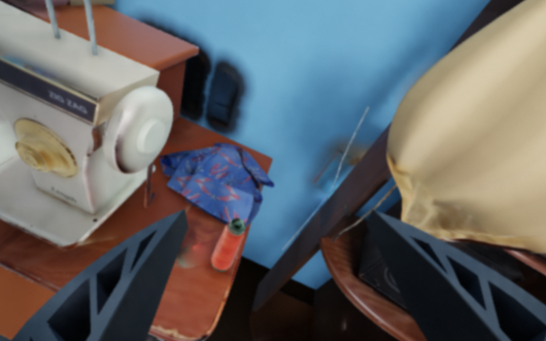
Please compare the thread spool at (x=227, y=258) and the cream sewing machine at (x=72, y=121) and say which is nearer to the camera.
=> the cream sewing machine
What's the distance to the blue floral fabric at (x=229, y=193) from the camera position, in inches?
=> approximately 19.0 inches
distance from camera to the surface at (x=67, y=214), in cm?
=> approximately 28.9 centimetres
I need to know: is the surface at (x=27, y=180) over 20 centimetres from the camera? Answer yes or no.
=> yes
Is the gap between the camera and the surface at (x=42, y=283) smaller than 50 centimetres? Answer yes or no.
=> yes
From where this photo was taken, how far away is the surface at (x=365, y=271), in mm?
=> approximately 540 millimetres
